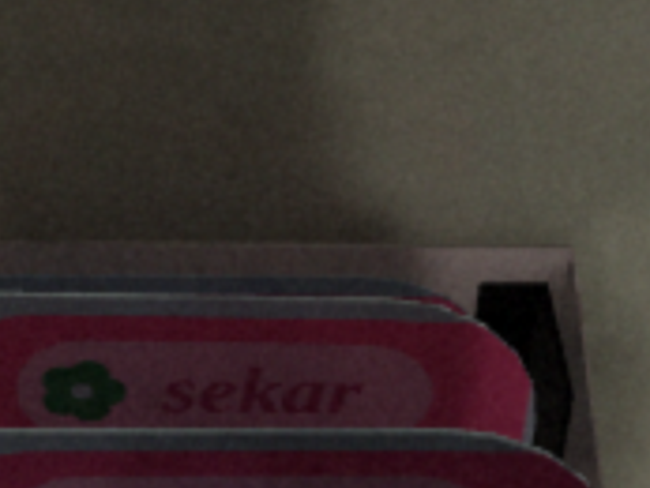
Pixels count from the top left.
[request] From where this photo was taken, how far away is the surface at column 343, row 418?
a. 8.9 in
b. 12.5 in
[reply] a. 8.9 in
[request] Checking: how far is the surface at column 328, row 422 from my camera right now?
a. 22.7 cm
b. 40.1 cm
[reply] a. 22.7 cm
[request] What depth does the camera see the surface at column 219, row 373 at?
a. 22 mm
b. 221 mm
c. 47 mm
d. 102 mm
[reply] b. 221 mm
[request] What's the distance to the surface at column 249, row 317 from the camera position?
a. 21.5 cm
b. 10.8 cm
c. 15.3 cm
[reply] a. 21.5 cm
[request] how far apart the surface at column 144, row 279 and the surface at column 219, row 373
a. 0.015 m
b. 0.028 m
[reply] b. 0.028 m
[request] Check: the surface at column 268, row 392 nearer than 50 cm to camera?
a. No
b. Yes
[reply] b. Yes
